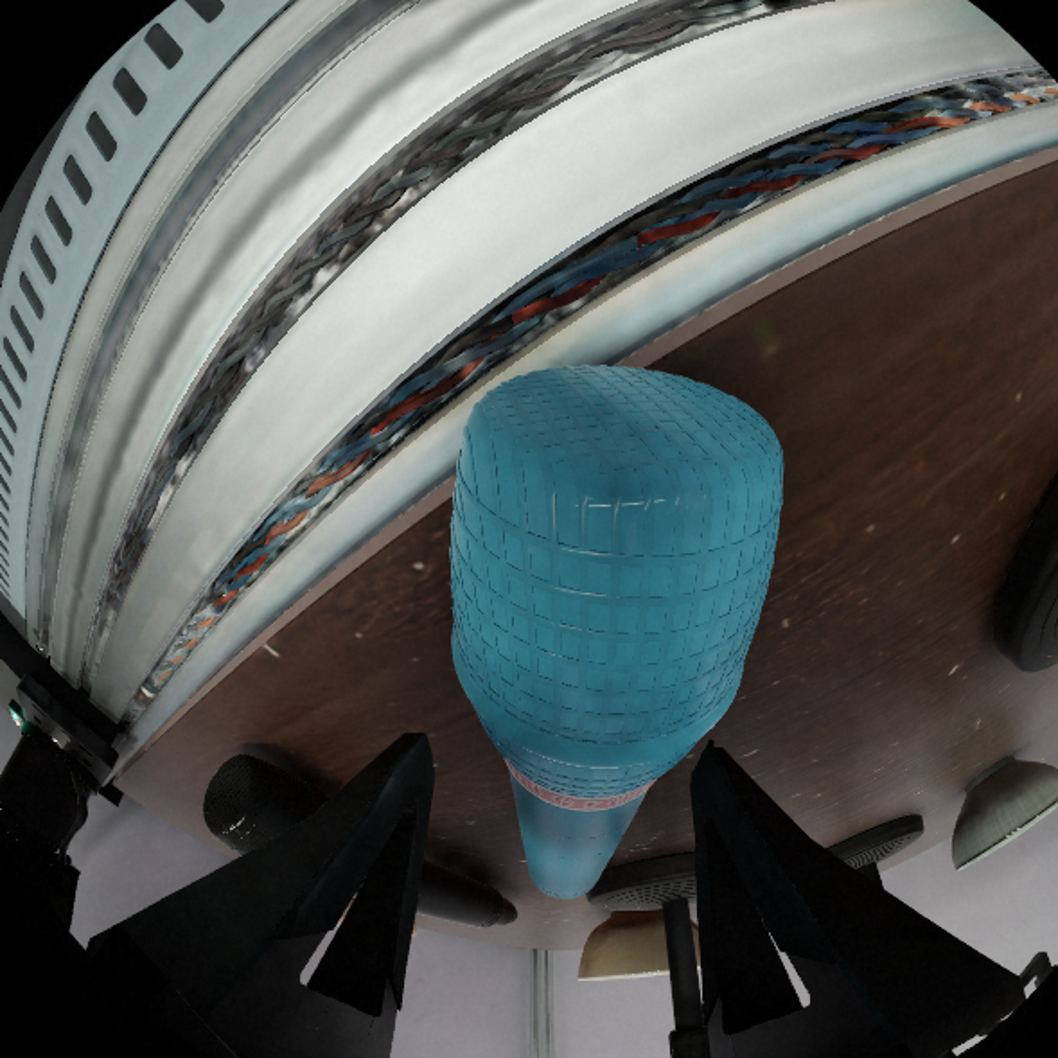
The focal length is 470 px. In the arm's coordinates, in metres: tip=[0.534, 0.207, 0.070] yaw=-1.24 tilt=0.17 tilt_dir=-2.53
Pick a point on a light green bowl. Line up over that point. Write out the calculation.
Light green bowl: pixel (996, 798)
Where the gripper would land: (562, 691)
Error right in the picture ≈ 0.293 m
Error up in the picture ≈ -0.149 m
Picture right, in the arm's axes = (cos(yaw), sin(yaw)) = (cos(-1.24), sin(-1.24)) = (0.325, -0.946)
Picture up, in the arm's axes = (-sin(yaw), cos(yaw)) = (0.946, 0.325)
Move = error right · picture right + error up · picture up = 0.293 · (0.325, -0.946) + (-0.149) · (0.946, 0.325) = (-0.046, -0.326) m
New position = tip + move = (0.534, 0.207) + (-0.046, -0.326) = (0.488, -0.119) m
Length of the move = √((-0.046)² + (-0.326)²) = 0.329 m
Lined up already (within 0.02 m)? 0.329 ≥ 0.02, so no
